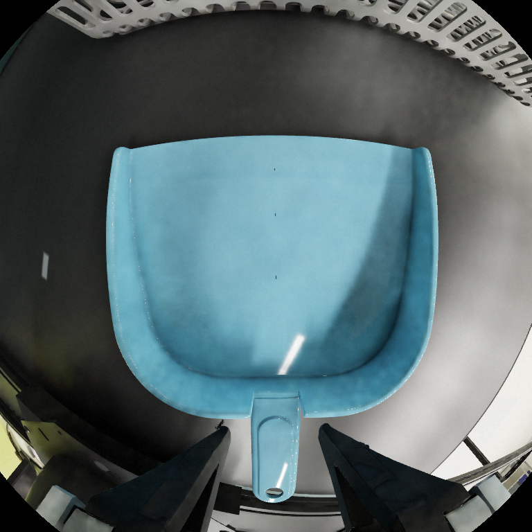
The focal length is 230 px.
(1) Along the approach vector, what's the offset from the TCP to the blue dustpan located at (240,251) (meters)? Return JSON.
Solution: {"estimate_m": 0.017}
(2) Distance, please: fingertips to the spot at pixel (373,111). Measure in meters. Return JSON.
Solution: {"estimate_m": 0.176}
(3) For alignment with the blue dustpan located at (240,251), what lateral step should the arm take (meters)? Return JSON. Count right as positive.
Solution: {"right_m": -0.016}
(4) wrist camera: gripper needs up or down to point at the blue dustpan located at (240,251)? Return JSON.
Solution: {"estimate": "up"}
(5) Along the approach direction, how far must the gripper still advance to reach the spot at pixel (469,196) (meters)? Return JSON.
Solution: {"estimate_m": 0.019}
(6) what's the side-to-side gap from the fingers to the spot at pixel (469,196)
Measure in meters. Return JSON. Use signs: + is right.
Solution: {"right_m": 0.123}
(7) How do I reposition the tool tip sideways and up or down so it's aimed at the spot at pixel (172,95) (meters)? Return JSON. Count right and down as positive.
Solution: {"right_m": -0.056, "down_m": -0.176}
